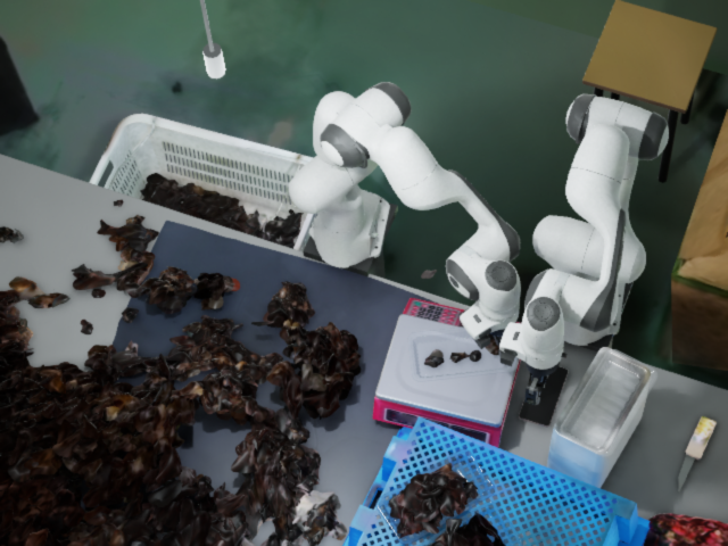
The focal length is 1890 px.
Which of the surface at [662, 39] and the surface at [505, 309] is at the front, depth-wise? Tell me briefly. That's the surface at [505, 309].
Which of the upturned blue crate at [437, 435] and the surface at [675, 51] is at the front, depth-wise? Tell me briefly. That's the upturned blue crate at [437, 435].
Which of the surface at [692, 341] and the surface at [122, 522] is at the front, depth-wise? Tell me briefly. That's the surface at [122, 522].
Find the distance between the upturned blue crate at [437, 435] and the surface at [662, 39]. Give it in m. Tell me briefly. 1.59 metres or so.
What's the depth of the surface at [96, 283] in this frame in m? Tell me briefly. Roughly 4.64 metres.
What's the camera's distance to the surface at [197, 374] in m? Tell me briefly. Roughly 4.52 metres from the viewpoint.
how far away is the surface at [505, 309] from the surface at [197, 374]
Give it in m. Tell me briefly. Somewhere around 0.84 metres.
